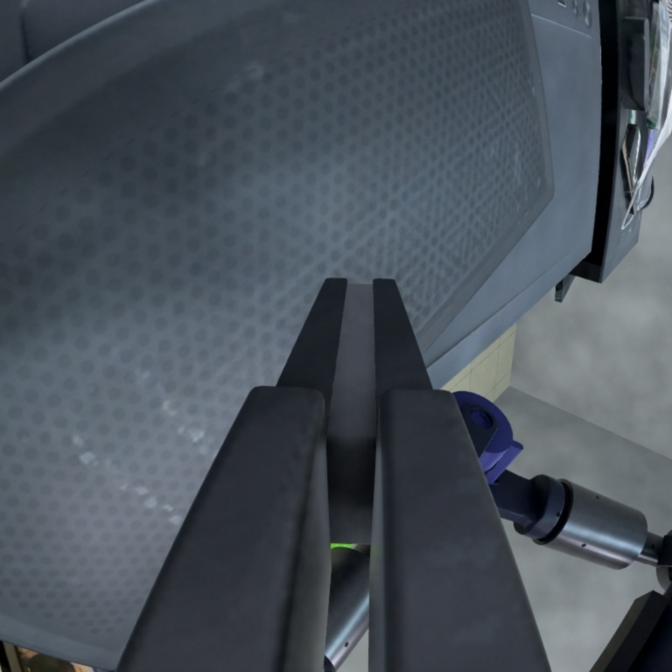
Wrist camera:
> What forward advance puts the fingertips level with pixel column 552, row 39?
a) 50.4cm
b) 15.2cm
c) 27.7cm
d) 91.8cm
b)
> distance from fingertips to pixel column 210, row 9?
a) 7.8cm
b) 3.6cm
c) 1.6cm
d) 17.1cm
a)
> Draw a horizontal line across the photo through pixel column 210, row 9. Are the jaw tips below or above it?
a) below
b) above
a)
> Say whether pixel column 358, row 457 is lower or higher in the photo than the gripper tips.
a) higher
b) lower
b)
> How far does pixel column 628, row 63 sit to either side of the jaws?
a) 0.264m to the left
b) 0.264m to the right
b)
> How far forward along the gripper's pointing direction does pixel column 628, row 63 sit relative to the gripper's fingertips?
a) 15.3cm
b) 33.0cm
b)
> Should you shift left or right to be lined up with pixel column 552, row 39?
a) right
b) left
a)
